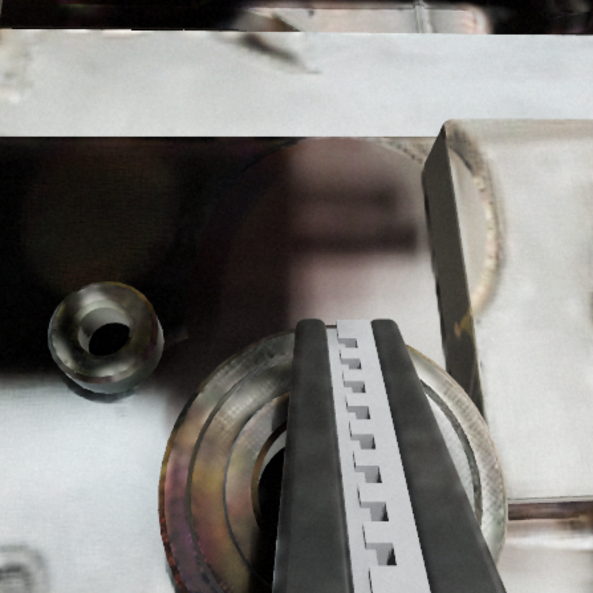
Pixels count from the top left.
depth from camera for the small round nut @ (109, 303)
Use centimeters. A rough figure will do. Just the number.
11
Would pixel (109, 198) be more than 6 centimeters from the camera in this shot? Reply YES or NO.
YES.
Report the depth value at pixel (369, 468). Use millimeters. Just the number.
52
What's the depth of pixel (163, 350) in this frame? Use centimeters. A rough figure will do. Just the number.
11
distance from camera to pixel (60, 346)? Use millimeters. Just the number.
103
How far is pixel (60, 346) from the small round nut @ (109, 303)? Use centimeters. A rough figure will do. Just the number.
1
